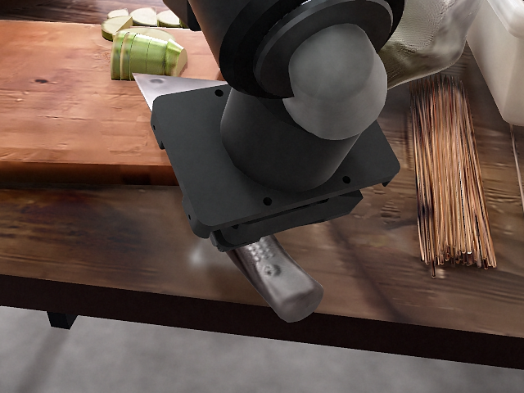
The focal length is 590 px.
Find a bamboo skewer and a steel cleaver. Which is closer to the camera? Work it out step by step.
Bamboo skewer: pixel (444, 187), depth ≈ 47.3 cm
Steel cleaver: pixel (284, 294), depth ≈ 29.8 cm
Depths: 29.8 < 47.3
Closer to the camera: steel cleaver
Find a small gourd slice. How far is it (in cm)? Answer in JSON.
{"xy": [112, 24], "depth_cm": 61.9}
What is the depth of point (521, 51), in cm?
50.6
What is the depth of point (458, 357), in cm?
39.2
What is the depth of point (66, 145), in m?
0.459
